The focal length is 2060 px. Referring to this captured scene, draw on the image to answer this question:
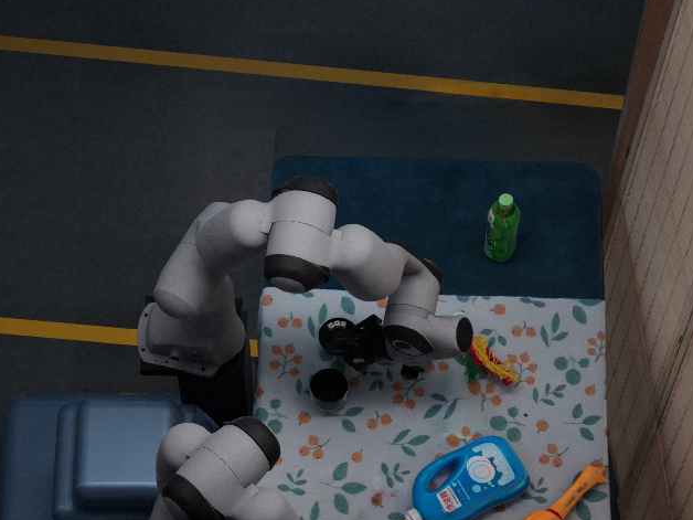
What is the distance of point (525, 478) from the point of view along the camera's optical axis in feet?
13.452

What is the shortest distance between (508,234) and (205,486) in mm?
1134

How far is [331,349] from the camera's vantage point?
428.2 centimetres

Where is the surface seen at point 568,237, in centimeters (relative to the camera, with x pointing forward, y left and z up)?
(441.6, -47.7, 4.7)

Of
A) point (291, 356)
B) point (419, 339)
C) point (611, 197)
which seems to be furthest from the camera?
point (611, 197)

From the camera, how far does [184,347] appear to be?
419.0 cm

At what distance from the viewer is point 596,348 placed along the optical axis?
4291mm

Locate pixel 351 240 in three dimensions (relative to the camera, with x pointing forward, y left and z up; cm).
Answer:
(370.4, -0.9, 3.6)

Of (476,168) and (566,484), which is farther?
(476,168)

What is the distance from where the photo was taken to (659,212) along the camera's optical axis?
4.165 metres

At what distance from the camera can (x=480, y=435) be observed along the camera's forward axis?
4.199 metres

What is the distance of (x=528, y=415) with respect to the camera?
13.846 feet

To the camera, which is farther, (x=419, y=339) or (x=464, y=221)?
(x=464, y=221)

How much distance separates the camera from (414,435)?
4.198m

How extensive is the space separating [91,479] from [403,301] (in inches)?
28.62

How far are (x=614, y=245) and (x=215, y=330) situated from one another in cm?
101.6

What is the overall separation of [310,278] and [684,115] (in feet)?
2.592

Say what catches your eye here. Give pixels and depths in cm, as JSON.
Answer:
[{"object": "black round container", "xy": [334, 393], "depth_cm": 423.7}, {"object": "colourful feather toy", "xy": [479, 352], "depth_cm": 423.7}, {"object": "green drink bottle", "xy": [501, 235], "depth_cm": 427.7}, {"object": "blue detergent bottle", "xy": [477, 483], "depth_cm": 408.8}, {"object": "orange rubber chicken", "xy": [585, 481], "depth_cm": 411.4}]
